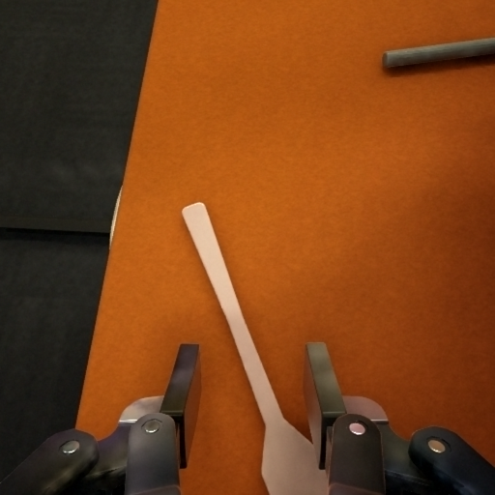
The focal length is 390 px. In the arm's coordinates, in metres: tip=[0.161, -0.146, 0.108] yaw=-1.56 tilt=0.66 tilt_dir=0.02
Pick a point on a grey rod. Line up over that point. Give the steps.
Grey rod: pixel (401, 58)
Going straight down, the gripper lands at: (251, 365)
Offset right in the picture ≈ 0.082 m
Offset up in the picture ≈ 0.159 m
Picture right, in the arm's axes = (cos(yaw), sin(yaw)) = (cos(-1.56), sin(-1.56)) = (0.011, -1.000)
Picture up, in the arm's axes = (-sin(yaw), cos(yaw)) = (1.000, 0.011)
Move = offset right · picture right + offset up · picture up = 0.082 · (0.011, -1.000) + 0.159 · (1.000, 0.011) = (0.160, -0.080) m
New position = tip + move = (0.161, -0.146) + (0.160, -0.080) = (0.321, -0.226) m
Length of the move = √(0.160² + (-0.080)²) = 0.179 m
Already lined up (within 0.02 m)? 0.179 ≥ 0.02, so no
